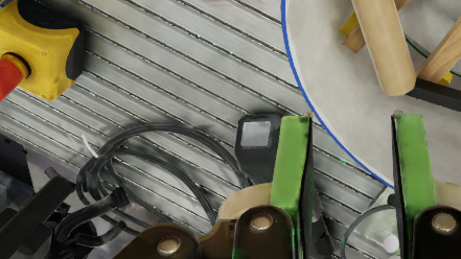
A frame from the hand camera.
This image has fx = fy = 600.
(1) In this image, how far are the gripper's fingertips from point (373, 15)?
Solution: Roughly 6 centimeters.
